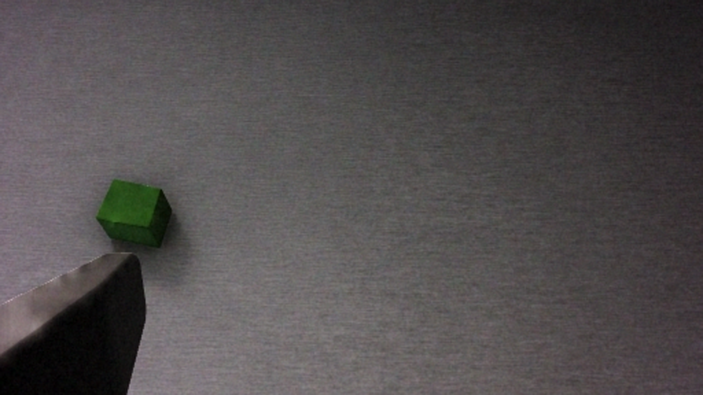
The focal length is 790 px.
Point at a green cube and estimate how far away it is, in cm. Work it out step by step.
Location: (132, 216)
Edges: (100, 205), (168, 220)
Size in the image = √((168 − 100)² + (220 − 205)²) = 70 px
Actual size ≈ 3.8 cm
Distance = focal length × actual size ÷ size in the image = 790 × 3.8 ÷ 70 = 42.9 cm
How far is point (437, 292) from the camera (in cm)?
42.3
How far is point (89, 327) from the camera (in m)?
0.091
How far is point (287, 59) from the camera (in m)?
0.502
